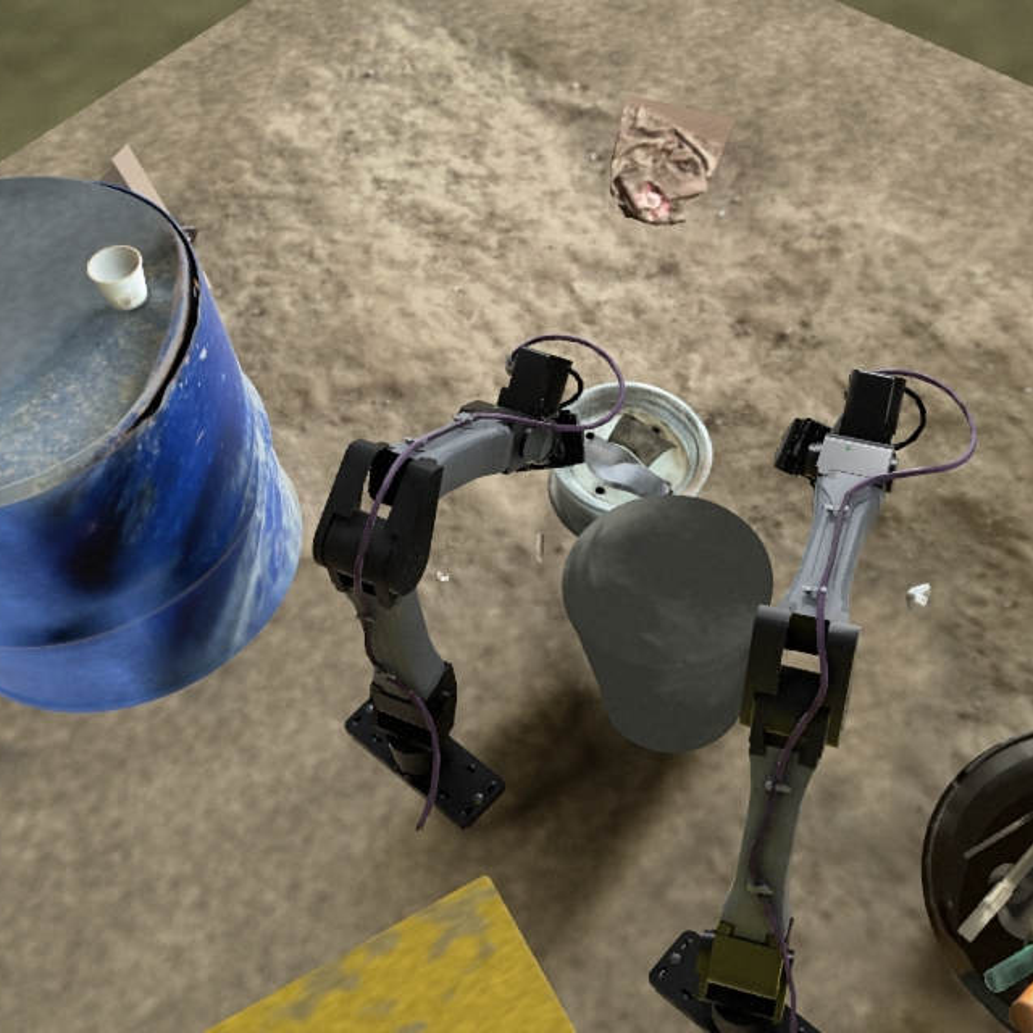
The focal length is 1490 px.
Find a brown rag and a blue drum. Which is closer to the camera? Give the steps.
Brown rag: at (646, 165), depth ~ 226.6 cm
Blue drum: at (100, 627), depth ~ 158.1 cm
Depths: 158.1 < 226.6
Closer: blue drum
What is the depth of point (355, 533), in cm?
137.9
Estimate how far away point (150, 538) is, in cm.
151.7
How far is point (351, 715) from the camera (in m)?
1.72
